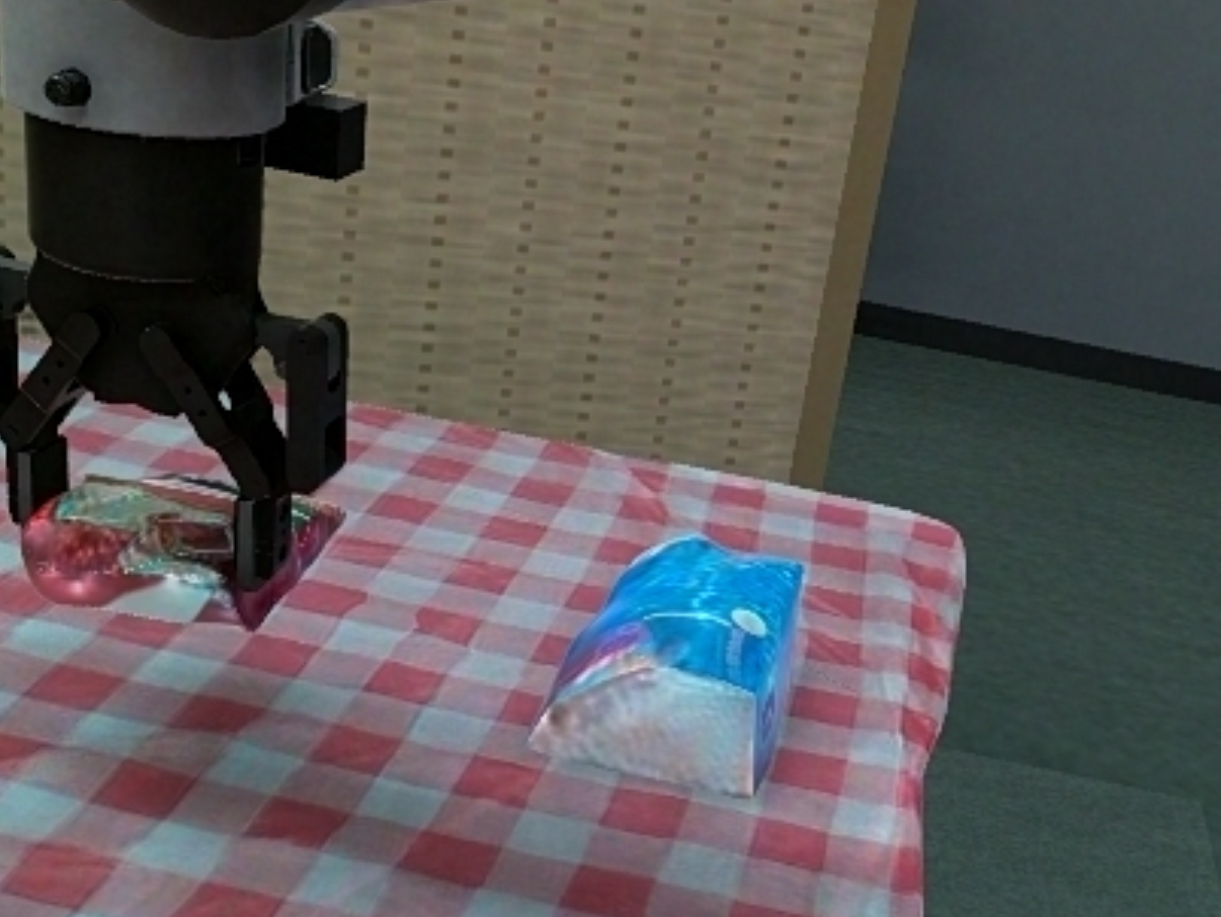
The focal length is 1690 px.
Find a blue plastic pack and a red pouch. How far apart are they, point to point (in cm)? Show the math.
Blue plastic pack: pixel (639, 678), depth ≈ 70.3 cm
Red pouch: pixel (171, 548), depth ≈ 61.1 cm
Difference across the image ≈ 17.1 cm
Depth difference = 70.3 − 61.1 = 9.2 cm
Total distance = √(difference across the image² + depth difference²) = √(17.1² + 9.2²) = 19.4 cm
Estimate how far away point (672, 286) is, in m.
1.359
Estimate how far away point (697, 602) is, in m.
0.737
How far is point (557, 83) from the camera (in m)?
1.258
